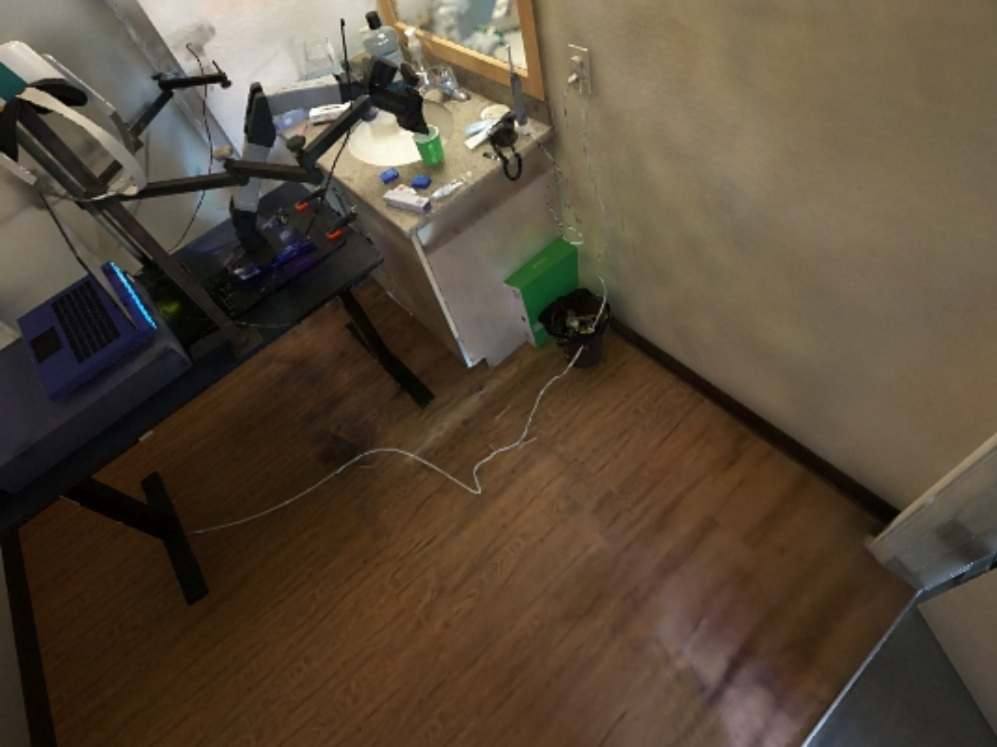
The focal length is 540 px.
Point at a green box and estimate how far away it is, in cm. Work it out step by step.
Location: (559, 259)
Opposite edges: (518, 316), (577, 267)
Apparent size = sqrt((577 - 518)**2 + (316 - 267)**2) = 77 px
True size ~ 28.4 cm
Depth = focal length * true size / apparent size = 540 * 28.4 / 77 = 199.2 cm
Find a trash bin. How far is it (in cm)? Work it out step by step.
Location: (586, 319)
Opposite edges: (562, 296), (602, 355)
Apparent size = sqrt((602 - 562)**2 + (355 - 296)**2) = 71 px
True size ~ 27.2 cm
Depth = focal length * true size / apparent size = 540 * 27.2 / 71 = 206.9 cm
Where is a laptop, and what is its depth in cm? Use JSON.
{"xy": [54, 338], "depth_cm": 138.2}
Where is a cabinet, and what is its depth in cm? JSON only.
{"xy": [457, 341], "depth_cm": 192.9}
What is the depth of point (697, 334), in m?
1.718
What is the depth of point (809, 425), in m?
1.567
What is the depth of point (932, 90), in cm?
82.1
